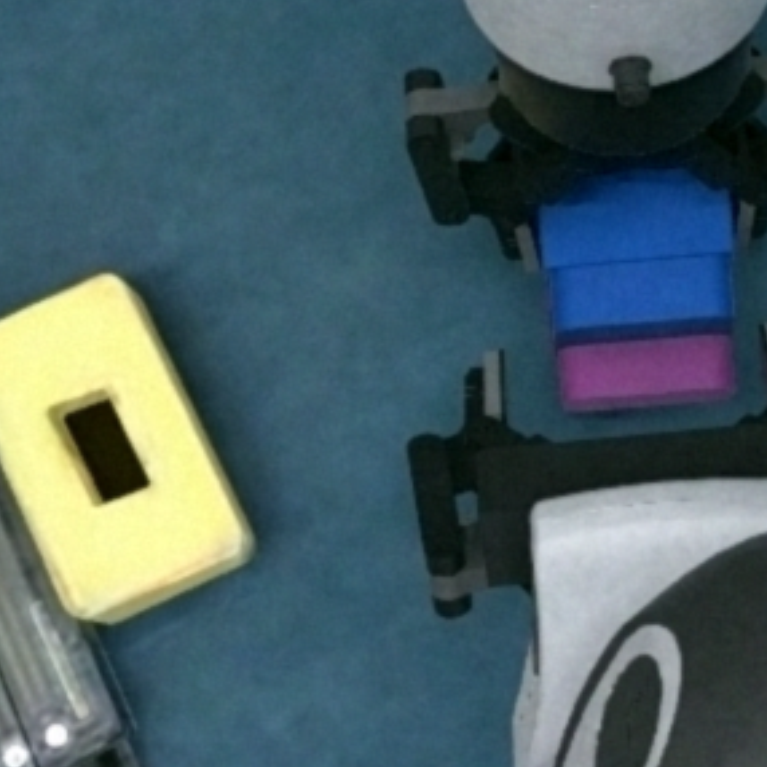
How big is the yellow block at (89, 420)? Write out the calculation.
True size ≈ 11.5 cm
Edges: (35, 303), (171, 597)
Apparent size = √((171 - 35)² + (597 - 303)²) = 324 px
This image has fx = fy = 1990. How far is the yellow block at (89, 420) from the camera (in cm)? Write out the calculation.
Depth = focal length · true size / apparent size = 1990 · 11.5 / 324 = 70.6 cm
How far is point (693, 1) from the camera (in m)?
0.496
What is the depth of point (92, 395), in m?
0.704
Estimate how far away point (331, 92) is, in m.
0.752
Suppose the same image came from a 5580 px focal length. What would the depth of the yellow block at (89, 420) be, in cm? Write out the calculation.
Depth = focal length · true size / apparent size = 5580 · 11.5 / 324 = 198.1 cm
